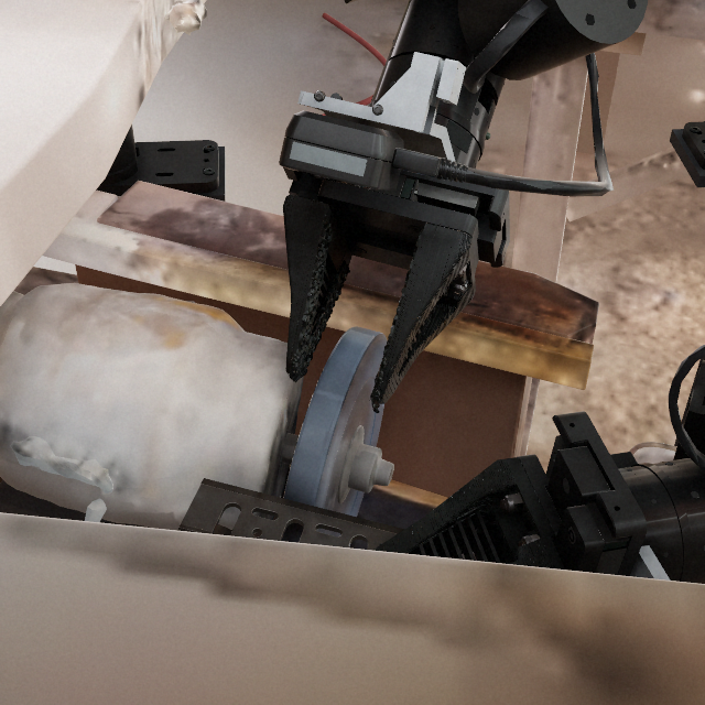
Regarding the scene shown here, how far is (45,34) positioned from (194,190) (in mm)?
634

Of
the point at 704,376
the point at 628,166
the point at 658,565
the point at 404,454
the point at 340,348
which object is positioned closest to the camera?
the point at 658,565

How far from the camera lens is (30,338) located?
0.52 meters

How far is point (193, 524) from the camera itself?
1.495ft

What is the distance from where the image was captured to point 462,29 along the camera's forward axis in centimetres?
47.3

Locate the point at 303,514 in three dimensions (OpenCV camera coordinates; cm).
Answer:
(-2.1, 7.0, 46.3)

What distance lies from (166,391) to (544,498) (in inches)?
7.12

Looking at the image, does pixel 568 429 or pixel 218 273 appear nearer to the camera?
pixel 568 429

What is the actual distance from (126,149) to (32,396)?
42.4cm

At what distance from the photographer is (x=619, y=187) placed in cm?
207.4

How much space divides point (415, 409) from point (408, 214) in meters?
0.18

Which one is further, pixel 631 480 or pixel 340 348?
pixel 340 348

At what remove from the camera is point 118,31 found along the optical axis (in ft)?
0.91

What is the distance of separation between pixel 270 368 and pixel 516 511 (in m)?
0.14

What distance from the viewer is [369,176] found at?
0.41m

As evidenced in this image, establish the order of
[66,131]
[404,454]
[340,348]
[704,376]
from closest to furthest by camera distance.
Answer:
1. [66,131]
2. [340,348]
3. [704,376]
4. [404,454]

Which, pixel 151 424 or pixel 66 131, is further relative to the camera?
pixel 151 424

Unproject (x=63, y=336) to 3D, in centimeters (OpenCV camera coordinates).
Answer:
(-14.0, -0.8, 52.0)

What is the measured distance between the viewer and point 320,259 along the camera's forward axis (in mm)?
472

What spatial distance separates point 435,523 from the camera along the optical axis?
1.483 feet

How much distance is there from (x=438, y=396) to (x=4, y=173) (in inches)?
15.90

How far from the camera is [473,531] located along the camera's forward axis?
1.484 ft

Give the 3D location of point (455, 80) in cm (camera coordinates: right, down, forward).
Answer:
(3.9, -10.3, 40.9)
